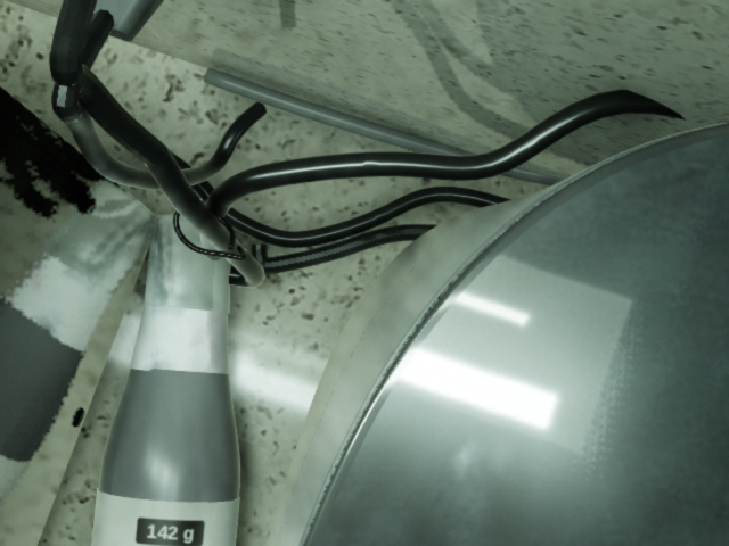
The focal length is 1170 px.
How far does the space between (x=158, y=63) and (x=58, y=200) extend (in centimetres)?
18.9

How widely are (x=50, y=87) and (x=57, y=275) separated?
173 millimetres

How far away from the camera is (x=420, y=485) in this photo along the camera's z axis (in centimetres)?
17.5

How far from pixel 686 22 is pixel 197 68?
0.262 meters

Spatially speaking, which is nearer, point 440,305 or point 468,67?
point 440,305

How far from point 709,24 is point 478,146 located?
0.199m

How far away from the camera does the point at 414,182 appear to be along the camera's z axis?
0.484 m

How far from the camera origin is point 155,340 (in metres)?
0.432

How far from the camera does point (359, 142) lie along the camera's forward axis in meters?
0.484

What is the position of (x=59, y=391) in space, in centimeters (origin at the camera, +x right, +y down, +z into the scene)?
(-10.1, 3.9, 38.8)

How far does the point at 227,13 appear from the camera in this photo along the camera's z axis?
0.390 meters

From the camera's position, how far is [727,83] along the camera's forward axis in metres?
0.298

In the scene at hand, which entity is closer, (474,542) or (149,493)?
(474,542)

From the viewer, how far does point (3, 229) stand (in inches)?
10.75

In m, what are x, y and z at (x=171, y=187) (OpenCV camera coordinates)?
(-0.052, -0.023, 0.316)

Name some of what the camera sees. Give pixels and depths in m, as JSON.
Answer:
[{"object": "cords", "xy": [379, 215], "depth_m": 0.475}]

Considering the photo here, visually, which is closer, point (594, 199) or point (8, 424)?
point (594, 199)

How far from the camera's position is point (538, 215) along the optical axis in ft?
0.578
